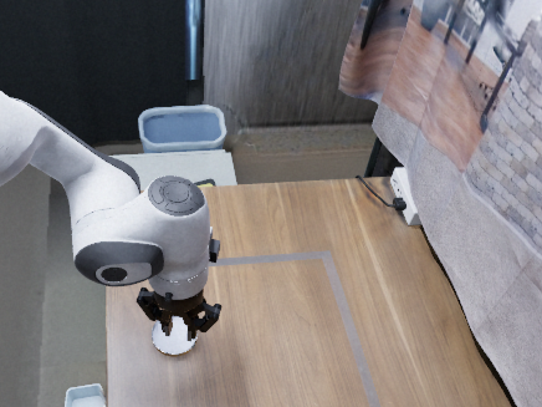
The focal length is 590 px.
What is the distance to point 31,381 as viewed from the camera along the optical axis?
1890mm

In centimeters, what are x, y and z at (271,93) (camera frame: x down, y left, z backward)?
(-48.5, -0.1, -266.5)

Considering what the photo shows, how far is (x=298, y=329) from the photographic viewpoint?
1.145m

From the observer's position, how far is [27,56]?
2258mm

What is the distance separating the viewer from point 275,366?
1.087 metres

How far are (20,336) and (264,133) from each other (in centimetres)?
142.4

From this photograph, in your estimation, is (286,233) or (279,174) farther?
(279,174)

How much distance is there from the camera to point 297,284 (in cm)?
121.6

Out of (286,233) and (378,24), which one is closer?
(286,233)

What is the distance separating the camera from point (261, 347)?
3.638 feet

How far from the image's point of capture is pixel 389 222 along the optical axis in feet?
4.457

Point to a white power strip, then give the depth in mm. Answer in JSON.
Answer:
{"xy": [412, 215], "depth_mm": 1331}

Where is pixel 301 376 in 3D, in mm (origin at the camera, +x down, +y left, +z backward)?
(315, -55, -1080)

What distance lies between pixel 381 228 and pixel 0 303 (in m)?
1.449

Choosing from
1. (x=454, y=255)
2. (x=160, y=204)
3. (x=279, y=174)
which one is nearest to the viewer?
(x=160, y=204)

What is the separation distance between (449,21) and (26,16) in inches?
63.18

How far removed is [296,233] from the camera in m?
1.306

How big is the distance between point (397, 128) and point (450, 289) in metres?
0.392
